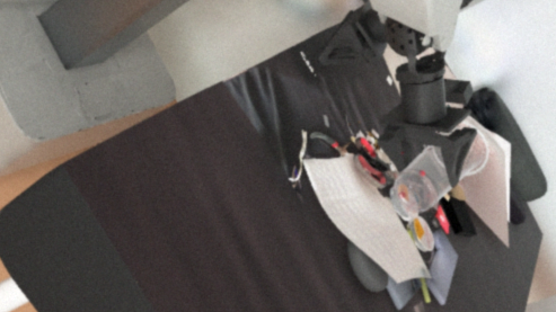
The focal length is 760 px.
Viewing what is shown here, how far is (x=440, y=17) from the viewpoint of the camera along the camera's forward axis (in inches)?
34.17

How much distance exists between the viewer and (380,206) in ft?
3.855

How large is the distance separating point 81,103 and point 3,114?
7.18 inches

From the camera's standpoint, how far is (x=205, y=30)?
207.7 centimetres

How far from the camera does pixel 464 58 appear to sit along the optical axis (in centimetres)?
182.8

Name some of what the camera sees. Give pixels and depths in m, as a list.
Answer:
- off-white patterned sheet (354, 194): 1.131 m
- clear plastic cup (425, 176): 0.990 m
- black handled scissors (360, 158): 1.195 m
- black box (464, 219): 1.428 m

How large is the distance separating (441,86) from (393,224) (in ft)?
0.897

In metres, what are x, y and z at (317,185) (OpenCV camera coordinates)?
(0.055, 0.041, 1.062)

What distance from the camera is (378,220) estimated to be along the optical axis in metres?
1.134

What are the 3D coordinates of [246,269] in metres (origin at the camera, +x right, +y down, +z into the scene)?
(-0.036, 0.130, 0.871)

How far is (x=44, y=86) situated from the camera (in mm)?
1454

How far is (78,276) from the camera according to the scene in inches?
29.93

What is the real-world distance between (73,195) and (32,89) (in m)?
0.766

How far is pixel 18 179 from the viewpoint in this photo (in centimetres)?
162.9

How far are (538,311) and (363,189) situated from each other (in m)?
0.972

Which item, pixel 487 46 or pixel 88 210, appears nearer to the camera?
pixel 88 210

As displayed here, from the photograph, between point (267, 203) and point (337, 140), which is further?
point (337, 140)

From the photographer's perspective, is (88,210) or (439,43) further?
(439,43)
